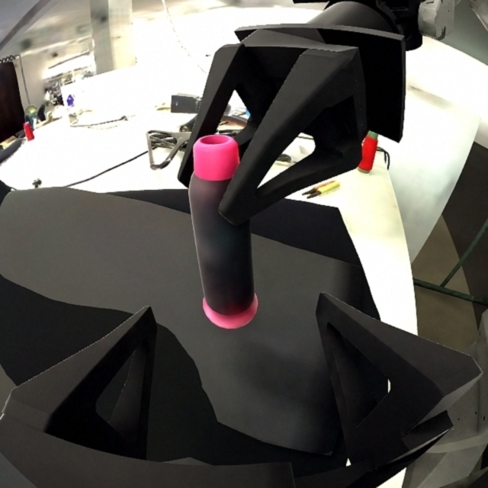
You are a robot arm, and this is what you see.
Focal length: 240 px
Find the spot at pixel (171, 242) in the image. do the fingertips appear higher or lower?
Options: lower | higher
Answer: lower
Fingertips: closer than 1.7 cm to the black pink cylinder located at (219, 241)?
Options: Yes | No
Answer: No
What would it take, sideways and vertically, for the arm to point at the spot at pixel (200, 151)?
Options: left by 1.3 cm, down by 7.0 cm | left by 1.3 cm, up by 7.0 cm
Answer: left by 1.3 cm, up by 7.0 cm
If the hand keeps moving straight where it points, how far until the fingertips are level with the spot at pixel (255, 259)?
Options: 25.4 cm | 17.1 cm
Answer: 17.1 cm
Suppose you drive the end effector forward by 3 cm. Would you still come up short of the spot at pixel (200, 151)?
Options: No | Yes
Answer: No
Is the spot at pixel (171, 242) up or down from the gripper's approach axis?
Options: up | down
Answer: down
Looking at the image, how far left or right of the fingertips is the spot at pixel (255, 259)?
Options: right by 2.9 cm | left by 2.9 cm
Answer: right by 2.9 cm
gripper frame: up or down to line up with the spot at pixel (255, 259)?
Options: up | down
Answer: down
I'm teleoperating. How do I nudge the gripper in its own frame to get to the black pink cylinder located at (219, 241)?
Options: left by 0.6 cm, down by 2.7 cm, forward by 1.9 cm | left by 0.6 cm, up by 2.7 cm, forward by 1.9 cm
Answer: left by 0.6 cm, up by 2.7 cm, forward by 1.9 cm
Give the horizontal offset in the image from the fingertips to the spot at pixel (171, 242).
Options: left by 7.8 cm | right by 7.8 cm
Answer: left by 7.8 cm
